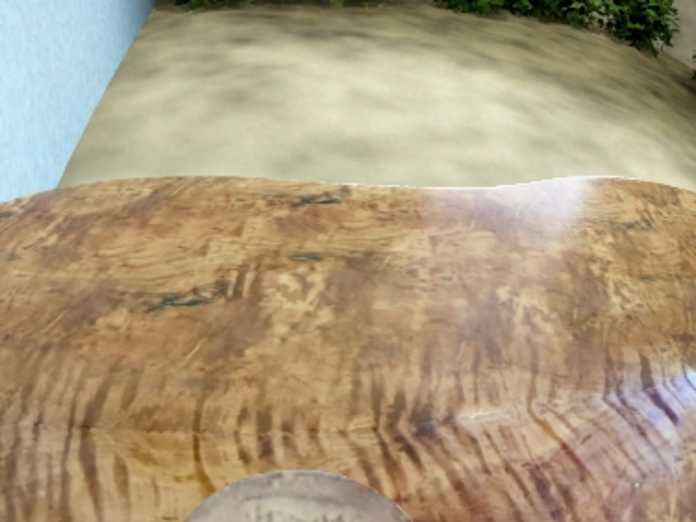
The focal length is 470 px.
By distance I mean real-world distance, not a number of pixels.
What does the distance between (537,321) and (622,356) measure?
0.252 feet

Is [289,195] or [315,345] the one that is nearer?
[315,345]

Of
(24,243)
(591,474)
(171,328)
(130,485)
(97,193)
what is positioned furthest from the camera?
(97,193)

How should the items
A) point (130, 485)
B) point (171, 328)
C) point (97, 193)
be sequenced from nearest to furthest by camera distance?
1. point (130, 485)
2. point (171, 328)
3. point (97, 193)

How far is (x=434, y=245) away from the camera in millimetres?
382

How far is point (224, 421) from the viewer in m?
0.251

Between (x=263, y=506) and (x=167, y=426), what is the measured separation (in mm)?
179

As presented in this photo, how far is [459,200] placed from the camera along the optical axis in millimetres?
433

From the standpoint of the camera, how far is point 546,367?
303 millimetres

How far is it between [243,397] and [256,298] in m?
0.078

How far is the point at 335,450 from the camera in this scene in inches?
9.69

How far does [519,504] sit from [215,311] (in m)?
0.229

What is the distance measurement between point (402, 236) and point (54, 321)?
0.278 m

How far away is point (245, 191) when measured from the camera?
1.349ft

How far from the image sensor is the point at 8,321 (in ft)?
0.912

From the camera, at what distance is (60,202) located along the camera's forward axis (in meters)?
0.381

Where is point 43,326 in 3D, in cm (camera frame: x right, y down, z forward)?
(-21.4, 4.5, 28.0)

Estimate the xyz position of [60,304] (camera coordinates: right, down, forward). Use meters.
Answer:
(-0.209, 0.030, 0.296)

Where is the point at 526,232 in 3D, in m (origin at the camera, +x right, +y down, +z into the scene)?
(0.164, -0.027, 0.411)

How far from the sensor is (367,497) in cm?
9.4

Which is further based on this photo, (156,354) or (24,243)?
(24,243)

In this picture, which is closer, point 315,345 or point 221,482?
point 221,482

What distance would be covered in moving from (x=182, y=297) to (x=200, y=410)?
3.63 inches
